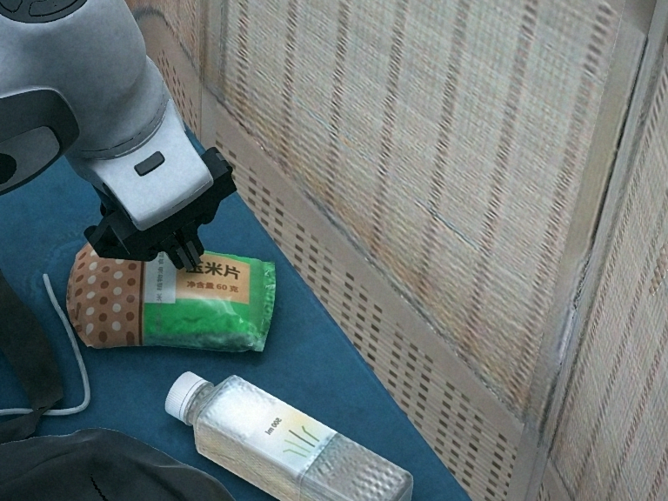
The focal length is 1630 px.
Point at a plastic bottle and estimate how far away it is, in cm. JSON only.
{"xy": [231, 409], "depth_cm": 124.6}
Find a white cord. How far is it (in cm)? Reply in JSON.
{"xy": [74, 342], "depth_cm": 134.2}
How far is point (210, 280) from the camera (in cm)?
133.7
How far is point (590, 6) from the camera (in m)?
1.279
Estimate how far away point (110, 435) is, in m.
1.263
